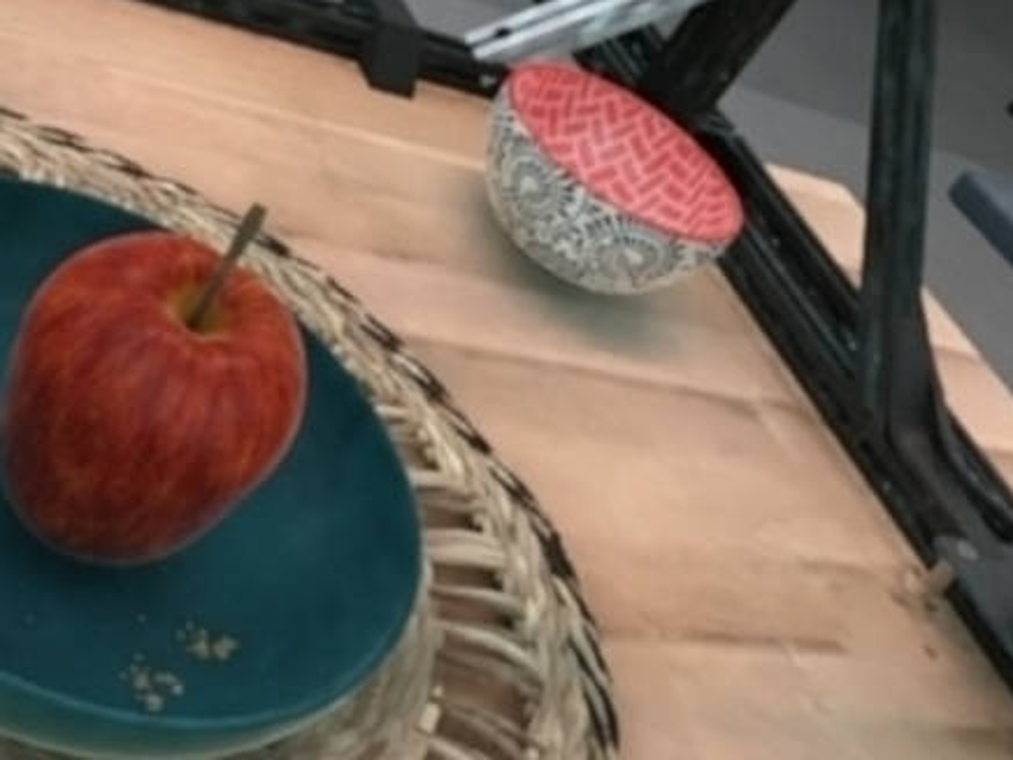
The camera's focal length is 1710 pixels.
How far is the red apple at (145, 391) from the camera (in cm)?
44.3
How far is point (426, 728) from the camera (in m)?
0.480
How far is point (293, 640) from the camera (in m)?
0.468
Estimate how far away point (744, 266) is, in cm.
82.6
